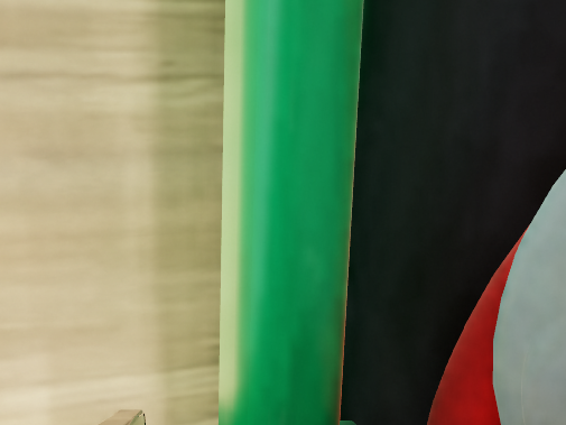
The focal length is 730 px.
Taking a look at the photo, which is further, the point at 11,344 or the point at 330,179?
the point at 11,344

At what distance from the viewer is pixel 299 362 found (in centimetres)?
7.6

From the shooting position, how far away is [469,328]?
84 millimetres

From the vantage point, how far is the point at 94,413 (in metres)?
0.14

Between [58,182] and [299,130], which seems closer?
[299,130]

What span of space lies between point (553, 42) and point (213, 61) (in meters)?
0.06

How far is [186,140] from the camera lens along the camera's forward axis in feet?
0.43

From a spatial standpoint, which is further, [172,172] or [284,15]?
[172,172]

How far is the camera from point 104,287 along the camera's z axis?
13.3 centimetres

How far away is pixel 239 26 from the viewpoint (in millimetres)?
72

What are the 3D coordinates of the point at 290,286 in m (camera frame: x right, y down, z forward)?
(0.001, 0.008, 0.074)

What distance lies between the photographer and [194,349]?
141mm

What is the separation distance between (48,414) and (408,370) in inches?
2.67

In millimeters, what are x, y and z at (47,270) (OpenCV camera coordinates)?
(-42, 10, 130)

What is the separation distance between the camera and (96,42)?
0.12 metres

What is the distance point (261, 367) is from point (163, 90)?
0.222ft

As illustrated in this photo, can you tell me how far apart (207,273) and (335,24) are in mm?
77
